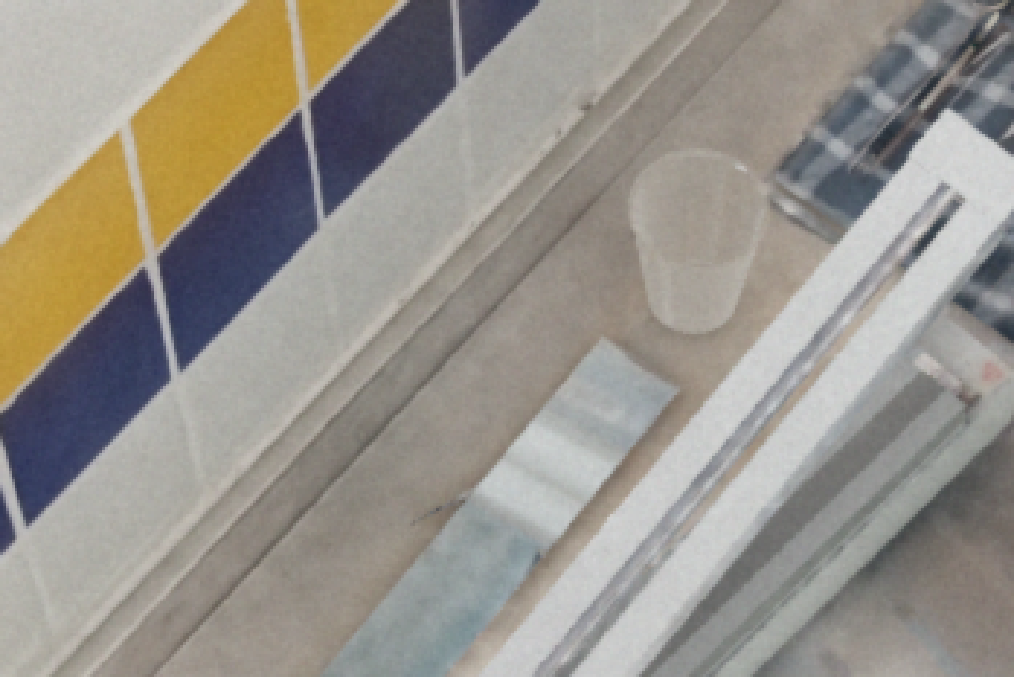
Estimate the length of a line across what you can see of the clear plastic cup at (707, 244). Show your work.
Physical size ≈ 6.6 cm
Opposite edges: (628, 214), (750, 261)
Size in the image = √((750 - 628)² + (261 - 214)²) = 131 px
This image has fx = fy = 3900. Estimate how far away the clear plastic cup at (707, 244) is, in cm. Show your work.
Distance from the camera = focal length × physical size / size in the image = 3900 × 6.6 / 131 = 196.5 cm
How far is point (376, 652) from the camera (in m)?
1.924
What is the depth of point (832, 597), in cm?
195.4
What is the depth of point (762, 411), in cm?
179.6
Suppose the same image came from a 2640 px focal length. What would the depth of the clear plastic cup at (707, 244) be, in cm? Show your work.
Distance from the camera = focal length × physical size / size in the image = 2640 × 6.6 / 131 = 133.0 cm
